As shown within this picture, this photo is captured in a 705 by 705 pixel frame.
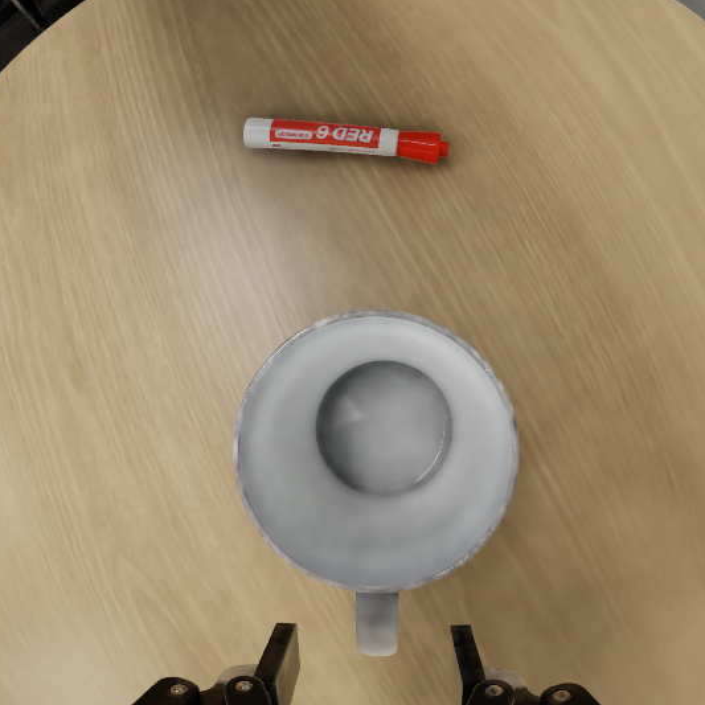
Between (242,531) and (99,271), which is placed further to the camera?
(99,271)

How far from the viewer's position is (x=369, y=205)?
0.28m

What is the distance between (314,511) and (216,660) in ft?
0.53

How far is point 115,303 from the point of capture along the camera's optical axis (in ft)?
0.96

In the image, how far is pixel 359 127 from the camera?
0.27 metres

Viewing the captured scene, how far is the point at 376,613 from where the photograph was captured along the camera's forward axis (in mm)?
160

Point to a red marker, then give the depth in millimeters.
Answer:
[359, 138], 270 millimeters

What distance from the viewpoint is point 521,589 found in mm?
258

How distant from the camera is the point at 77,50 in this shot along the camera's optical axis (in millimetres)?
317

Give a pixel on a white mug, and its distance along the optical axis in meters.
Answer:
(336, 479), 0.259 meters

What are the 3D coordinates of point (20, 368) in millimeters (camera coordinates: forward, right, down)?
(298, -228, 11)

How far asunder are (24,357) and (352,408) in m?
0.23

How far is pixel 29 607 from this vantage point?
0.934 feet

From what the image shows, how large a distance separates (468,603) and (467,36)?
1.173 ft

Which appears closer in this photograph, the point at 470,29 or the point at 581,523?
the point at 581,523

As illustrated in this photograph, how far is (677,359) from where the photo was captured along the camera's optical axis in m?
0.26

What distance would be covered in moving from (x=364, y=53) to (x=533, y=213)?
0.502ft

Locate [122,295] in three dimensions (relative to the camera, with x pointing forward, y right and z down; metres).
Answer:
(0.294, -0.144, -0.035)
